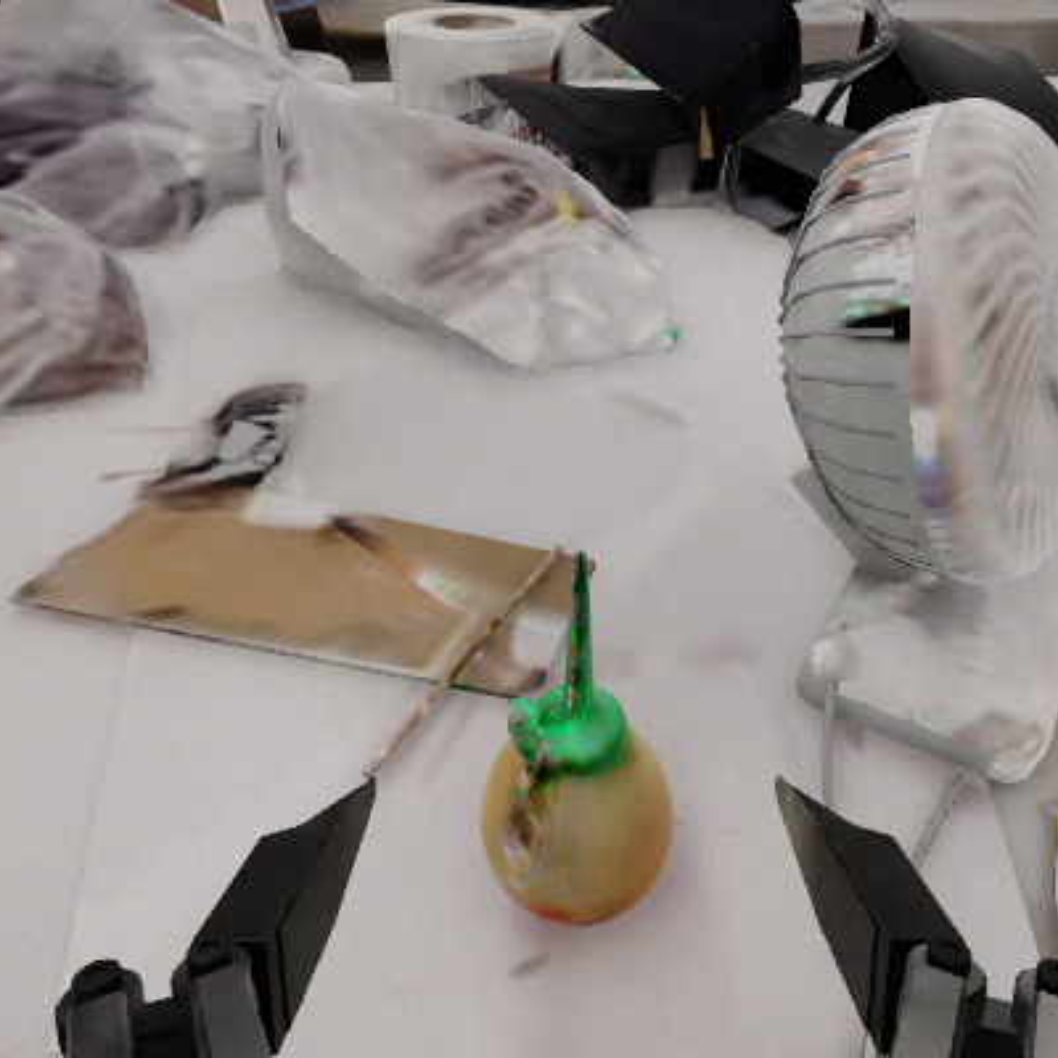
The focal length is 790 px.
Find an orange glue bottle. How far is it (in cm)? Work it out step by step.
Location: (538, 839)
Edge pixels: (481, 843), (673, 813)
Size in pixels = √((673 − 481)² + (843 − 813)²) = 194 px
True size ≈ 5.8 cm
Distance from the camera = focal length × true size / size in pixels = 790 × 5.8 / 194 = 23.6 cm
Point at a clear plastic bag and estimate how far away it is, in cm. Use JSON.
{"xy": [480, 268], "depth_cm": 51.5}
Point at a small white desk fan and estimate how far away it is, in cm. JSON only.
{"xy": [977, 395], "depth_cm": 21.4}
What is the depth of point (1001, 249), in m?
0.217
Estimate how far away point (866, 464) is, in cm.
23.2
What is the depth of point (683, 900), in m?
0.260
